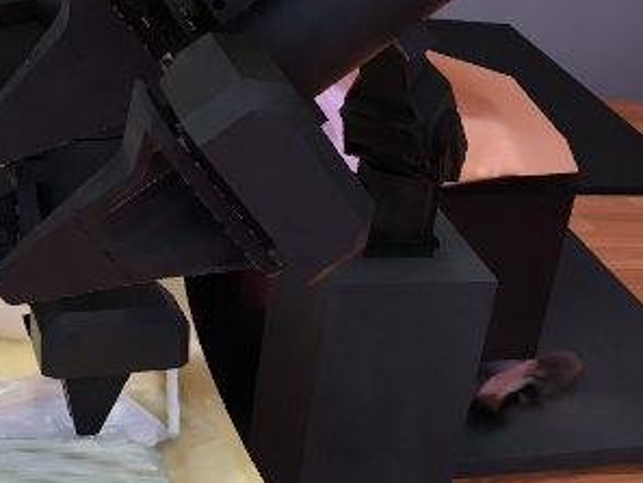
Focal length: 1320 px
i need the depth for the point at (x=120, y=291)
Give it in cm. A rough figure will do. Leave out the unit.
58
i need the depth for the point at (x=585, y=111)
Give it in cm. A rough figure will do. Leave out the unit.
160
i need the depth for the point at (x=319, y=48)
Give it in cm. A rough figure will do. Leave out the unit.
40
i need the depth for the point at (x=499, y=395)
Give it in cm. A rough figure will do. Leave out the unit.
169
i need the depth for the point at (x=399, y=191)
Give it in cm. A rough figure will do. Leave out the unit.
103
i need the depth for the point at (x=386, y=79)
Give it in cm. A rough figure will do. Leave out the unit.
94
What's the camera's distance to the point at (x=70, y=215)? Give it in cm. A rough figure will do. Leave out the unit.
37
